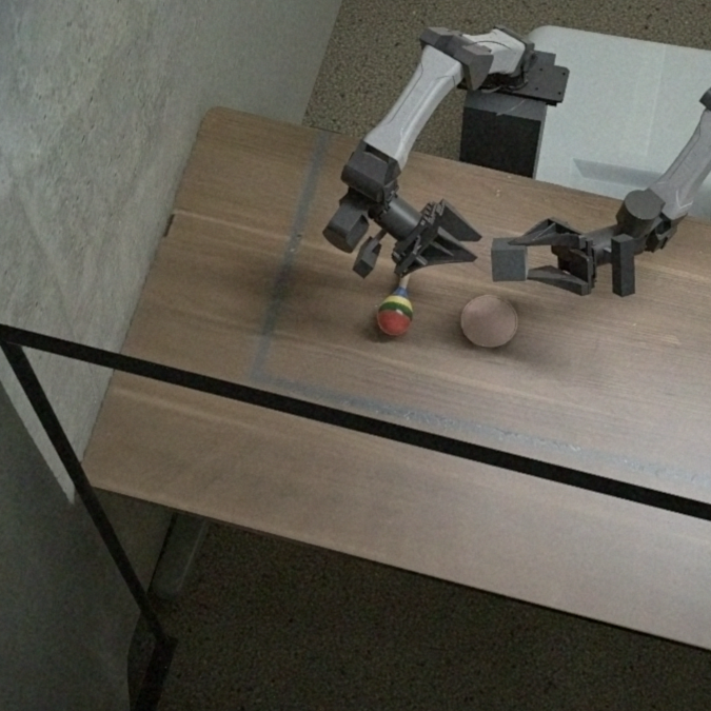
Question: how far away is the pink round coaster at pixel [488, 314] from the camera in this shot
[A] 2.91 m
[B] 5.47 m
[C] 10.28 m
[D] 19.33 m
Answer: [A] 2.91 m

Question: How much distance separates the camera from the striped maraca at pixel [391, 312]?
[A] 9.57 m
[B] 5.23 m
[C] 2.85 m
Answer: [C] 2.85 m

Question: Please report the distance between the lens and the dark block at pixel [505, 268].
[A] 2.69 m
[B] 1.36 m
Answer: [A] 2.69 m

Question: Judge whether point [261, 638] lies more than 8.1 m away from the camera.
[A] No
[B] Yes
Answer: [A] No

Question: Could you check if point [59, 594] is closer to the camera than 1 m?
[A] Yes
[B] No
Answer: [B] No

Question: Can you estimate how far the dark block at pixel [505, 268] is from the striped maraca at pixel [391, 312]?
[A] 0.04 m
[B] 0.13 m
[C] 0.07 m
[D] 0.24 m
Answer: [D] 0.24 m

